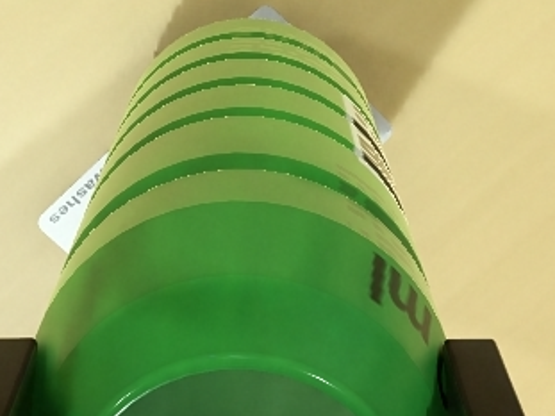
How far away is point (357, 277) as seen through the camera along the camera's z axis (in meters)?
0.169

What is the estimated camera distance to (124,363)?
0.157 meters

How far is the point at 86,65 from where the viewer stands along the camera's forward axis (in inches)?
13.02

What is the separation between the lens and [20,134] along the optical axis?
33.6 cm

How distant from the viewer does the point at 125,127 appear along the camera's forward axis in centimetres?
25.6

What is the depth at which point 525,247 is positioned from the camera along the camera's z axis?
13.73 inches

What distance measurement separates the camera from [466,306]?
1.160 ft

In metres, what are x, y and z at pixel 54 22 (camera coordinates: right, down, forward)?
(-0.057, -0.048, 0.327)

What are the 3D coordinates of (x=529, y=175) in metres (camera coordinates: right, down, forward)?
(0.067, -0.009, 0.343)

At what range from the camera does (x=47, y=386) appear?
6.59 inches

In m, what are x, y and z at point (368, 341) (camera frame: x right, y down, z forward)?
(0.011, 0.017, 0.161)

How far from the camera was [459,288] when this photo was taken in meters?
0.352
